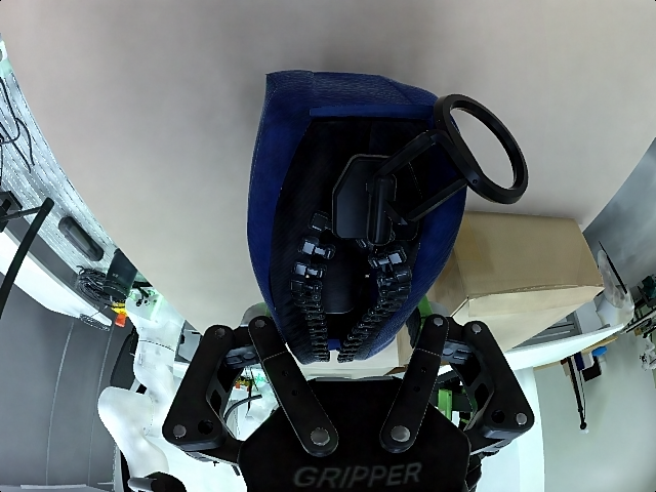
The black elongated box at (x=92, y=249) and the dark blue bag at (x=347, y=134): distance? -> 0.722 meters
So how far away from us is the black elongated box at (x=92, y=249) in this picture? -> 0.513 meters
depth check: the dark blue bag at (x=347, y=134) vs the point at (x=540, y=125), which is farther -> The point at (x=540, y=125)
What depth does the camera see the point at (x=105, y=135) at? -> 0.168 meters
Does the point at (x=308, y=304) fall at a range of less than 0.2 meters from the camera? -> Yes
Which is nearest the camera out of the point at (x=330, y=369) and the point at (x=190, y=198)? -> The point at (x=190, y=198)
Can you tell how far the point at (x=436, y=176) is from the camera? -> 0.075 meters
Measure how far the point at (x=105, y=135) and the point at (x=190, y=198) are from each other. -> 0.099 meters
